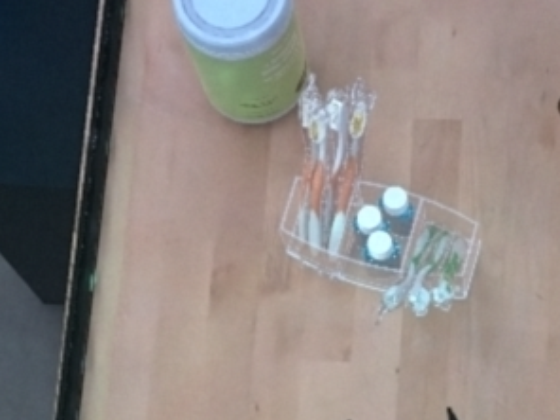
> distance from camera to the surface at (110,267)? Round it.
6 feet
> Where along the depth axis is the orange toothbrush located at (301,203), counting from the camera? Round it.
6 feet
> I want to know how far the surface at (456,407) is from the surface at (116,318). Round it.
1 foot
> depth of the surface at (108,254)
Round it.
6 feet
